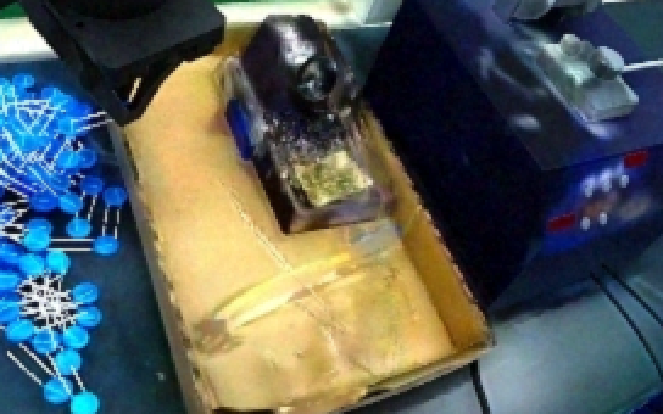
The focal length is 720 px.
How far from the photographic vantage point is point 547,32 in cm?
50.1

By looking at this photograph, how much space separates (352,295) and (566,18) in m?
0.263

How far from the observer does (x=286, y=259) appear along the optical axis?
18.55 inches

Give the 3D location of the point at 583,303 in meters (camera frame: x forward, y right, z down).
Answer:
(0.528, 0.189, 0.071)

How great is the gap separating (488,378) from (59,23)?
326 mm

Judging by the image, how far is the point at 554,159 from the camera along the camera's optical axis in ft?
1.363

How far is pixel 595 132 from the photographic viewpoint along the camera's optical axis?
444mm

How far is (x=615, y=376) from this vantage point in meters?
0.496

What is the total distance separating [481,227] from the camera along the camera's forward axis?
0.466 meters

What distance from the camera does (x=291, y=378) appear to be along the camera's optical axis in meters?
0.422

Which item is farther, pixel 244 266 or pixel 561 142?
pixel 244 266

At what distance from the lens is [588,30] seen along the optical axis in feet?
1.711

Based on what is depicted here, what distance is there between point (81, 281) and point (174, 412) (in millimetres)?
94

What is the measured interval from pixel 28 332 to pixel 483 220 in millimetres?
272

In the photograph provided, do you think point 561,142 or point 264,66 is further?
point 264,66

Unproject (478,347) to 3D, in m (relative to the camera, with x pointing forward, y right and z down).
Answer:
(0.436, 0.091, 0.084)

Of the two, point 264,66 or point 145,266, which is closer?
point 145,266

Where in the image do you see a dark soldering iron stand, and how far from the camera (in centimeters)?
(291, 79), 49.1 centimeters
